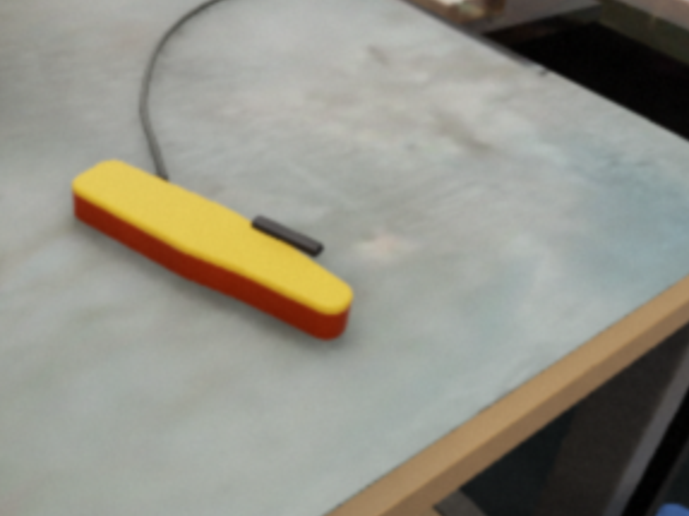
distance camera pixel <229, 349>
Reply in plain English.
That's 11.2 in.
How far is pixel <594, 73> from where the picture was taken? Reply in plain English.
49.7 in.
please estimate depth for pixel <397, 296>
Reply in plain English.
I'd say 12.5 in.
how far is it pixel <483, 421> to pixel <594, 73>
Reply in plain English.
About 43.1 in.
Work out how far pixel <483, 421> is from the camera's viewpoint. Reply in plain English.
It's roughly 10.9 in from the lens.
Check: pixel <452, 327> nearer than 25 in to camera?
Yes
